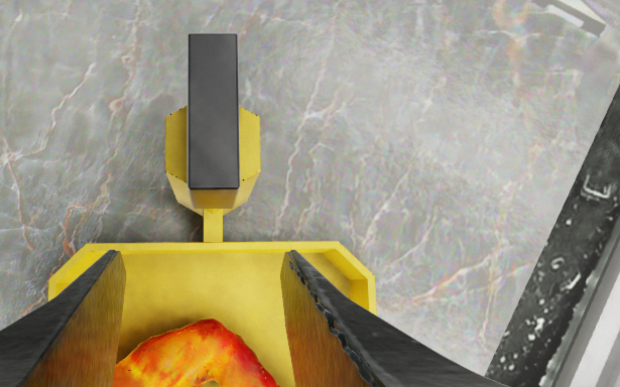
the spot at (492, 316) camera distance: 11.1 inches.
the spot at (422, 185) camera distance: 11.2 inches.
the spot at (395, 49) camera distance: 11.6 inches.
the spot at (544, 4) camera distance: 12.2 inches.
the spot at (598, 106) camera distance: 12.1 inches.
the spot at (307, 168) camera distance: 10.9 inches.
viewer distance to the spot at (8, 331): 3.4 inches.
